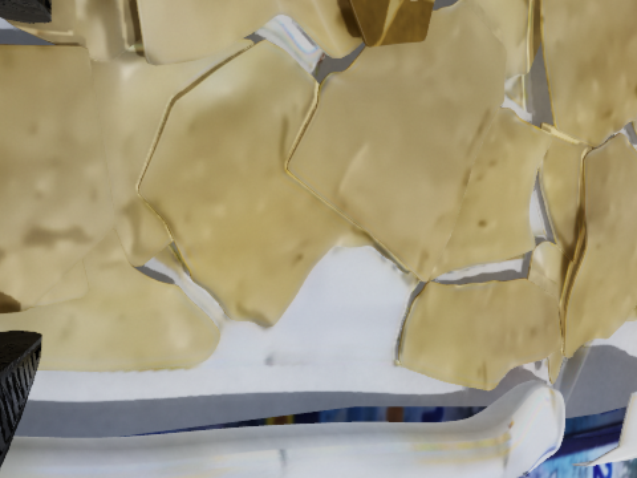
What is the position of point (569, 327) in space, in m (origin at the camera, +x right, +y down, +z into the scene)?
(0.115, 0.040, 0.342)

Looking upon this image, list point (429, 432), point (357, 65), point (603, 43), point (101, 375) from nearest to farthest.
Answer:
1. point (101, 375)
2. point (357, 65)
3. point (429, 432)
4. point (603, 43)

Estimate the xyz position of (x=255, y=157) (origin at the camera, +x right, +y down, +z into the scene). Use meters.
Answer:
(-0.020, -0.026, 0.237)

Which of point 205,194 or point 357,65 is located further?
point 357,65

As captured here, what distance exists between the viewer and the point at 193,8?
216 mm

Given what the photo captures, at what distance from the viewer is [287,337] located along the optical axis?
0.263 metres

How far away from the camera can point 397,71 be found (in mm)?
264

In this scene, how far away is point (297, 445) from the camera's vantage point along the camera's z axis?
239 mm

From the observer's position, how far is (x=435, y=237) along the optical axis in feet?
0.916

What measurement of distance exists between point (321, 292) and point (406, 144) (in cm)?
6.2

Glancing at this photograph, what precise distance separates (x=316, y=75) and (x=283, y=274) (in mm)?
70

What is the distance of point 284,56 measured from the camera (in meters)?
0.243

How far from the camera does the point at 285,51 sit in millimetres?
243

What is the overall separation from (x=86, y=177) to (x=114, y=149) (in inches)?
0.51

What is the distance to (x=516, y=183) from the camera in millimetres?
314

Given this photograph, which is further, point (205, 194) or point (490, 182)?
point (490, 182)

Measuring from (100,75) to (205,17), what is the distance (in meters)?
0.036

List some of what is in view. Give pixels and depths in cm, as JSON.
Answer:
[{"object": "cracker", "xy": [611, 169], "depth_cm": 34.8}]
